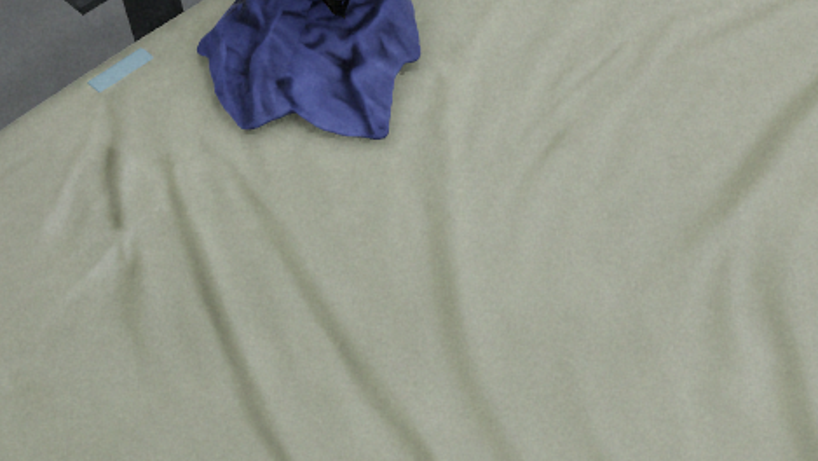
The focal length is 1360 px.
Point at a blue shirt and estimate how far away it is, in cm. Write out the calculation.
Location: (253, 58)
Endpoints: (204, 36), (420, 53)
Span in the image = sqrt((420 - 204)^2 + (53 - 36)^2) = 217 px
Physical span ≈ 23.8 cm
Distance = focal length * physical span / span in the image = 1360 * 23.8 / 217 = 149.2 cm
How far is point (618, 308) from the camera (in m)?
1.31
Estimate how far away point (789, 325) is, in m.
1.31
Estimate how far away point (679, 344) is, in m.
1.29
